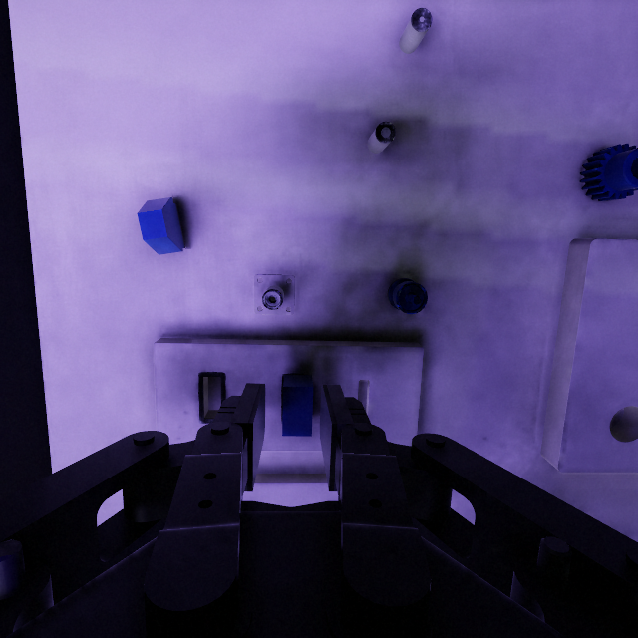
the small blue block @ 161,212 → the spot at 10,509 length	10.2 centimetres
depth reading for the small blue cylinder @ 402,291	17.2 centimetres
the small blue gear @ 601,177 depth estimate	17.1 centimetres
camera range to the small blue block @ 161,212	14.9 centimetres
